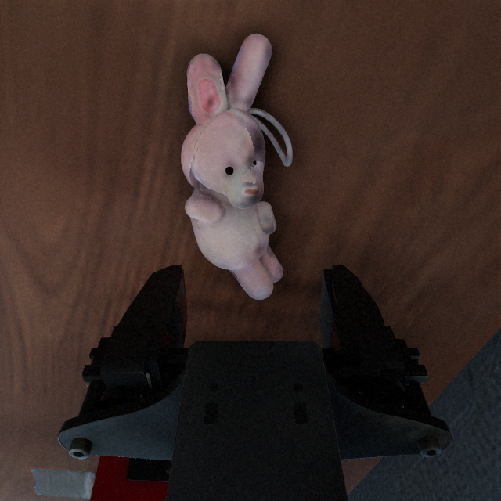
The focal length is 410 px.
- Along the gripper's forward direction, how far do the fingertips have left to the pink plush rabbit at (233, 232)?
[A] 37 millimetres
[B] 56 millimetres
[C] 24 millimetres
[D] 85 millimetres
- [C]
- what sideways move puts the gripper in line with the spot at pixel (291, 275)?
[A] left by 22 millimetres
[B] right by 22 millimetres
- [B]
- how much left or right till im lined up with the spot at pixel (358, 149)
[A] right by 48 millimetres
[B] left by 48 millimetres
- [A]
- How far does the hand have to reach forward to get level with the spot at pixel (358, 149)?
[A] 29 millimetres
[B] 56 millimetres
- [B]
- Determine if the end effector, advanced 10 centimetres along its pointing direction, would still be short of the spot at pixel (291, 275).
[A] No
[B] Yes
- [A]
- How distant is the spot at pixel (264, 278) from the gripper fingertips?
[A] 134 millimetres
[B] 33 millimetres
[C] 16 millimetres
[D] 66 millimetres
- [B]
